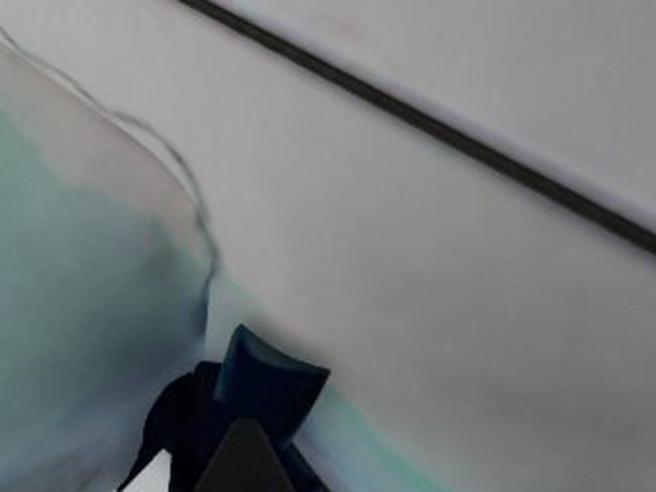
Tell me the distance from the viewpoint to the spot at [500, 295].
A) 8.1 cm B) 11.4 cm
A)
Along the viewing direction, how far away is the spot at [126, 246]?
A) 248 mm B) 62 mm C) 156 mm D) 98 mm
D)
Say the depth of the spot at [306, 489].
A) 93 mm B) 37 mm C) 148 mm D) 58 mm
C)
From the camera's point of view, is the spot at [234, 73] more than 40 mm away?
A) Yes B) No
A)
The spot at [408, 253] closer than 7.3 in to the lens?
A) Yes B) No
A)
